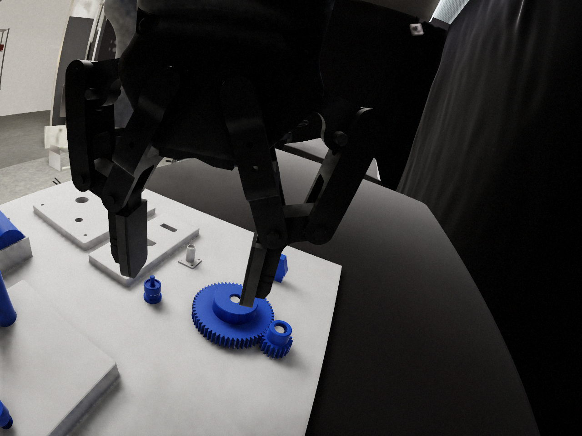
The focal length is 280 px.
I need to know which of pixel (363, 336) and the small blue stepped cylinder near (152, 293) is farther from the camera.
Pixel (363, 336)

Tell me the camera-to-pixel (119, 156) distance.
9.3 cm

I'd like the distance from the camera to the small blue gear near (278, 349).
17.5 cm

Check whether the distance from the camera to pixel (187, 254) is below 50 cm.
Yes

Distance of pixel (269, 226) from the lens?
11.2 cm

